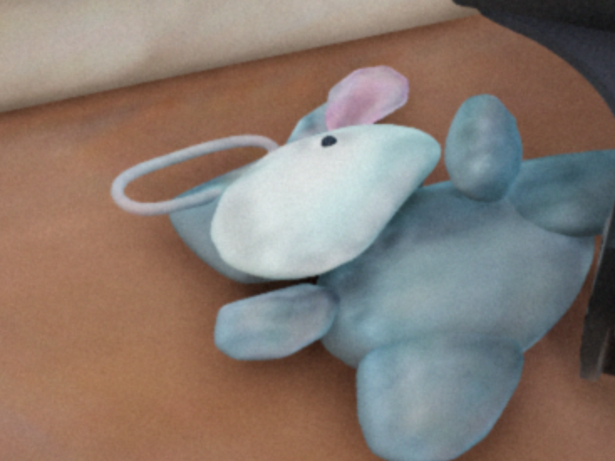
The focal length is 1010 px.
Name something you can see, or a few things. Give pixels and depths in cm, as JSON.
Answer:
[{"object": "grey plush toy", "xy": [434, 312], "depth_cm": 16.5}]

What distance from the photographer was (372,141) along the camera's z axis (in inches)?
6.86

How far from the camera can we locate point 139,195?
216 mm

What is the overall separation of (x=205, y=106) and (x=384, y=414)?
3.80 inches

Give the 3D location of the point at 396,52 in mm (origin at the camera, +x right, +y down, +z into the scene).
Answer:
(21, -42, 238)

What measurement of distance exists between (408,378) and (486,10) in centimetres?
6.3

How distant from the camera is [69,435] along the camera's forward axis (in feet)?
0.60

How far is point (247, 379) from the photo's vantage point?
18.8cm

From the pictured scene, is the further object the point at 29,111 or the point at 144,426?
the point at 29,111

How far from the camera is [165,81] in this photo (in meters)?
0.24

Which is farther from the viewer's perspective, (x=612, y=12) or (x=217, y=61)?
(x=217, y=61)

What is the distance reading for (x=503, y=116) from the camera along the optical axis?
0.522 feet

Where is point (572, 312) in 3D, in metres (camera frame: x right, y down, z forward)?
(0.050, 0.015, 0.193)

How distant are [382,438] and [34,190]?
101 millimetres

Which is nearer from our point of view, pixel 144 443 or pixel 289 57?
pixel 144 443

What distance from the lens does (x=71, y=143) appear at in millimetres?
226

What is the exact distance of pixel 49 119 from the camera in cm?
23.1

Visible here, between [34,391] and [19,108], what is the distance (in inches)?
3.01
